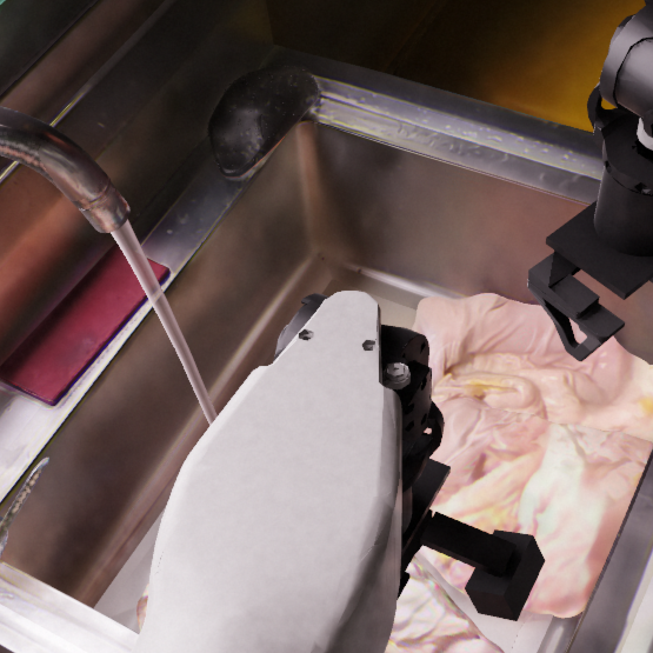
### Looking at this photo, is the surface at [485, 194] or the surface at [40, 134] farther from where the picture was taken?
The surface at [485, 194]

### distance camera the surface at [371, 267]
109.2 centimetres

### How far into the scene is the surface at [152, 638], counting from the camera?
36.4 centimetres

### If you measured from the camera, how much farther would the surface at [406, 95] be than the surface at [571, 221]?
30.5 centimetres

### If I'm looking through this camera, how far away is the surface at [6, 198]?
77.4 centimetres

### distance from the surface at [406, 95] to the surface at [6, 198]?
39.5 centimetres

